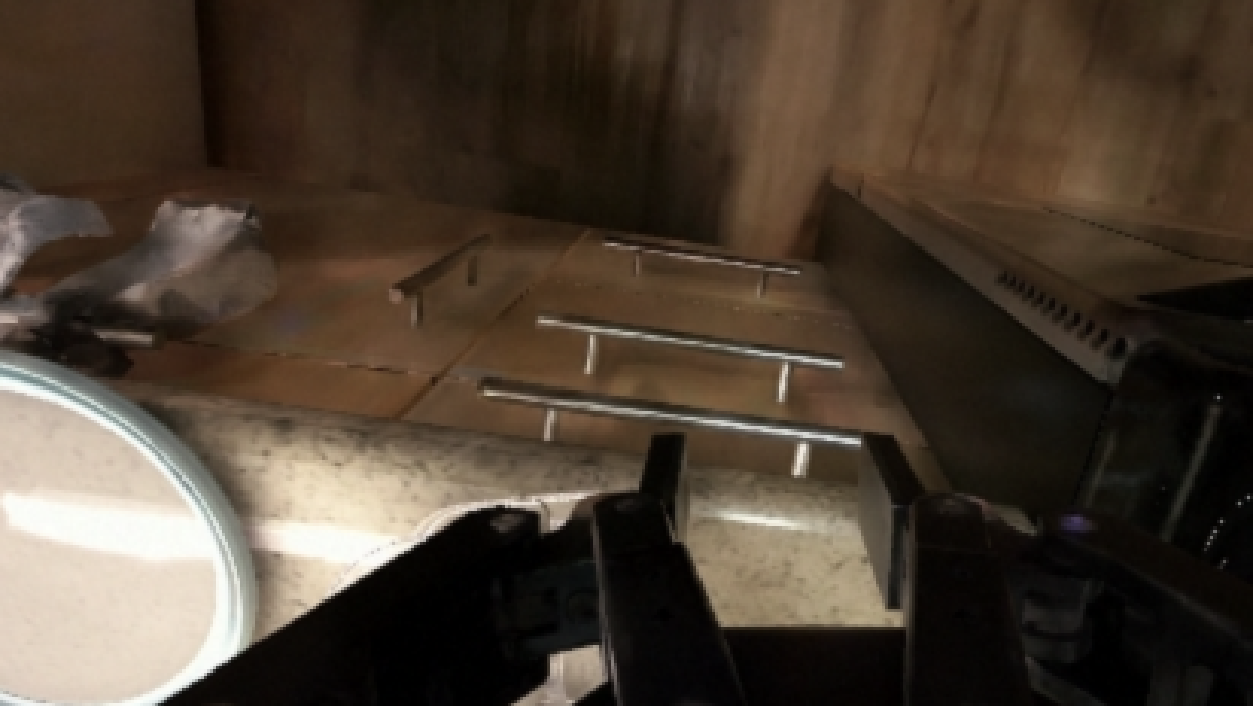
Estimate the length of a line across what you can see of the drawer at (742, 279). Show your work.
Actual span ≈ 31.2 cm
Edge pixels: (568, 253), (841, 295)
Span in the image = √((841 − 568)² + (295 − 253)²) = 276 px
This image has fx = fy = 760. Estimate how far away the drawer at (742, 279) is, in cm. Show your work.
Depth = focal length × actual span / span in the image = 760 × 31.2 / 276 = 85.9 cm
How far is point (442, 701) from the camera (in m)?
0.102
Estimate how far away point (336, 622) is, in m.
0.091
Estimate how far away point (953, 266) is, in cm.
49.1
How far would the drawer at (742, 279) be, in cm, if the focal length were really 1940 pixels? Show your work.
Depth = focal length × actual span / span in the image = 1940 × 31.2 / 276 = 219.3 cm
